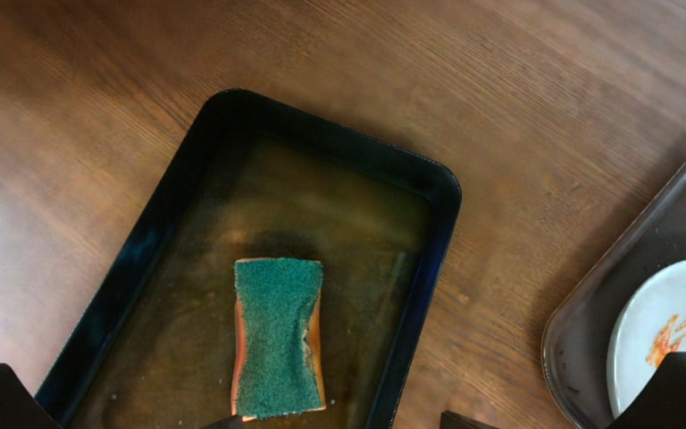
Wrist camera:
Farther one, the surface at (x=138, y=144) or the surface at (x=493, y=41)? Return JSON.
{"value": "surface at (x=493, y=41)"}

Tell me the distance from the viewpoint to the surface at (x=288, y=259). Measure in meters. Return JSON.
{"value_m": 0.271}

What's the extra depth of the surface at (x=29, y=236) beyond the surface at (x=266, y=364)? Measure in meters. Return JSON.
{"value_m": 0.042}

Straight-line distance, the surface at (x=493, y=41) to the surface at (x=138, y=144)? Measure in meters. Return JSON.
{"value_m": 0.311}

From where this photo was taken, how far away is the surface at (x=45, y=232)? Measure in meters. Return JSON.
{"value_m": 0.298}

What's the z-distance of the surface at (x=87, y=142) from the camera? Measure in meters. Return JSON.
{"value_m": 0.321}

Estimate how far the surface at (x=266, y=364) lies from the surface at (x=288, y=259) in the physical scene. Measure in meters. Return JSON.
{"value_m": 0.063}

Please determine how far apart the surface at (x=87, y=142) and the surface at (x=29, y=236) are. Measure in meters. Return JSON.
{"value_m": 0.078}

